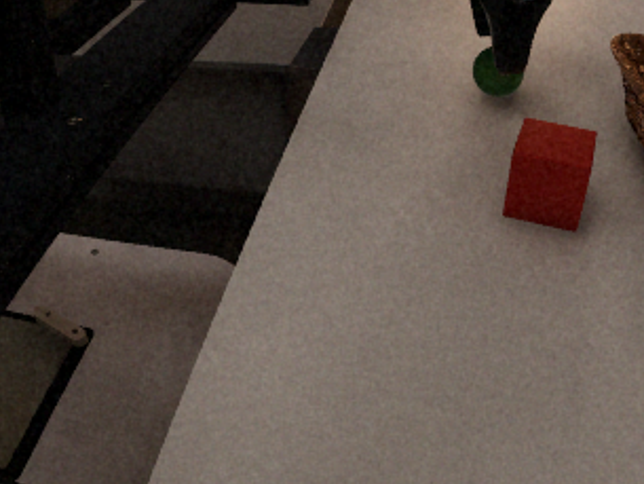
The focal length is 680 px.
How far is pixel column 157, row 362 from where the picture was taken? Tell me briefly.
Roughly 68 cm from the viewpoint.
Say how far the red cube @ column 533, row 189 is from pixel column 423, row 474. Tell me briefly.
~20 cm
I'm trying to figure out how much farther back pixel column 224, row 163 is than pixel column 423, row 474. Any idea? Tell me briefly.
Depth difference is 120 cm.
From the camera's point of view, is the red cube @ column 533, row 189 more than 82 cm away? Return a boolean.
false
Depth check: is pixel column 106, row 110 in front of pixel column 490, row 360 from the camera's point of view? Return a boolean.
false
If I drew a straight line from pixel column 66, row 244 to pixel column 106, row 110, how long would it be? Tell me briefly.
Estimated: 47 cm.
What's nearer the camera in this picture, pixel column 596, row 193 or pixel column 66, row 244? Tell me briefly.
Pixel column 596, row 193 sits closer.
